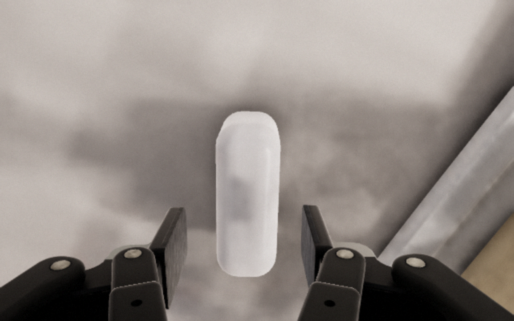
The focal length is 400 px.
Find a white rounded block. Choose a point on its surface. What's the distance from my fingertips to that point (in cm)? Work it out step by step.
Where the fingertips would meet: at (244, 226), depth ≈ 16.5 cm
White rounded block: at (255, 208), depth ≈ 18.4 cm
Forward = object depth - fingertip depth = 18.4 - 16.5 = 1.9 cm
Right of the fingertips ≈ 0.5 cm
Down from the fingertips ≈ -0.5 cm
Total distance = sqrt(forward^2 + right^2 + down^2) = sqrt(1.9^2 + 0.5^2 + (-0.5)^2) = 2.0 cm
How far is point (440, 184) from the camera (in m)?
0.226
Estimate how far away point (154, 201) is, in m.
0.240
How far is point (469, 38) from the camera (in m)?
0.213
